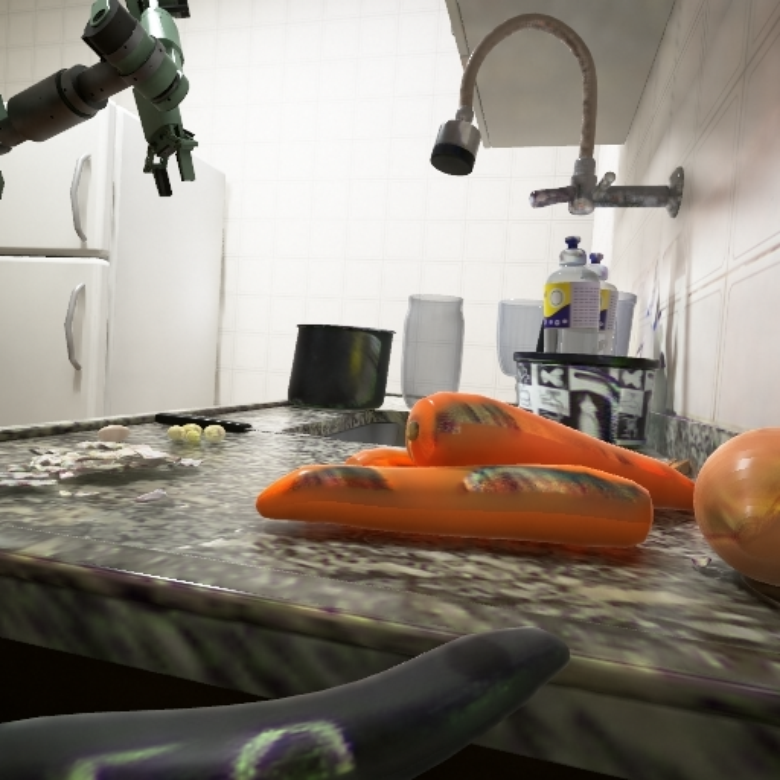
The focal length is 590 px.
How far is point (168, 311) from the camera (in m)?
2.056
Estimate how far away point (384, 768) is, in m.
0.087
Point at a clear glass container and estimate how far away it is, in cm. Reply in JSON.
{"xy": [419, 374], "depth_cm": 93.9}
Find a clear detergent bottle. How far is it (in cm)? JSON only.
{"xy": [572, 305], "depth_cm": 64.6}
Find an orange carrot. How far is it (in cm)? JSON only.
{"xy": [575, 492], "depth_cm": 25.1}
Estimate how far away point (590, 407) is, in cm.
63.2
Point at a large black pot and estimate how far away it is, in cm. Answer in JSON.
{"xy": [328, 355], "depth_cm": 86.1}
